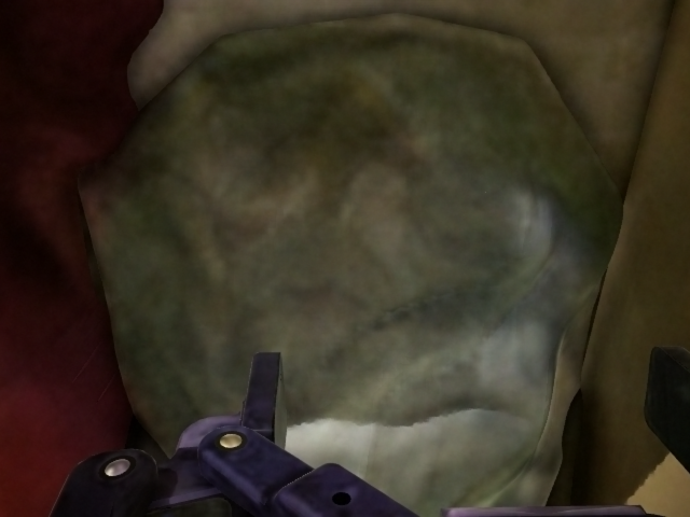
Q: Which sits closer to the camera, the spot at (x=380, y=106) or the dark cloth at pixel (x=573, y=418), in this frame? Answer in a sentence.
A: The spot at (x=380, y=106) is the nearer one.
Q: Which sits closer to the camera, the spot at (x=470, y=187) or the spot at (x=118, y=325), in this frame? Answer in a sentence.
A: The spot at (x=470, y=187) is the nearer one.
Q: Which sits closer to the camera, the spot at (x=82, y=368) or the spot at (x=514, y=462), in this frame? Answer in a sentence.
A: The spot at (x=514, y=462) is the nearer one.
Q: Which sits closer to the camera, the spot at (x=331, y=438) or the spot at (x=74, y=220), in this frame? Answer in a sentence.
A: The spot at (x=331, y=438) is the nearer one.
